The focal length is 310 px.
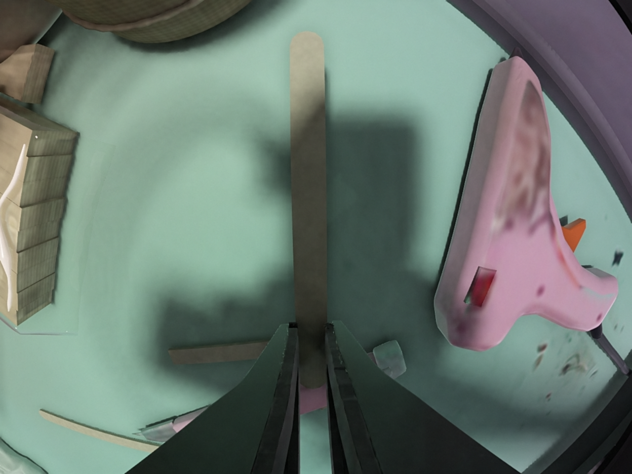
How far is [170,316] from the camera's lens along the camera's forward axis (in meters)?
0.131

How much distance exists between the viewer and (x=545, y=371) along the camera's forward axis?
14.9 centimetres

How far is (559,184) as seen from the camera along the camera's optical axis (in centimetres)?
12.1

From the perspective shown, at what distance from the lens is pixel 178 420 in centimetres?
14.0

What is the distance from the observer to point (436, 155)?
117 millimetres

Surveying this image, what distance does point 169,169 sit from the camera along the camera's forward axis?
0.115 metres

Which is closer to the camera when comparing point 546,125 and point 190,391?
point 546,125

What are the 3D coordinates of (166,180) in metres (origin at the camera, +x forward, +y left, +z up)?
(0.116, 0.060, 0.023)

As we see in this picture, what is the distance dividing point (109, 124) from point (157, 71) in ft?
0.101

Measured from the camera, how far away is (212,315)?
0.429ft

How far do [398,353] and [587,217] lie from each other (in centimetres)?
12.7

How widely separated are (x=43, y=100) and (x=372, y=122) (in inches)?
6.22

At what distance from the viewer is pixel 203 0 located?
73 millimetres

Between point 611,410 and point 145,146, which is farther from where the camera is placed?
point 611,410

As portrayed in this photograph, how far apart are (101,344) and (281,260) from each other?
0.112 meters

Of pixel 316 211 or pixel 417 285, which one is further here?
pixel 417 285

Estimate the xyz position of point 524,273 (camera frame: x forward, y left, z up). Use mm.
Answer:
(102, -80, -14)

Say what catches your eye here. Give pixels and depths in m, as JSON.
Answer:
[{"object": "popsicle stick", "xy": [305, 167], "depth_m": 0.084}, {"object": "glue gun cable", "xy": [617, 361], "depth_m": 0.138}, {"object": "cut stick", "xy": [190, 352], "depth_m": 0.133}, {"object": "pink hot glue gun", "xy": [500, 238], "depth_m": 0.099}]
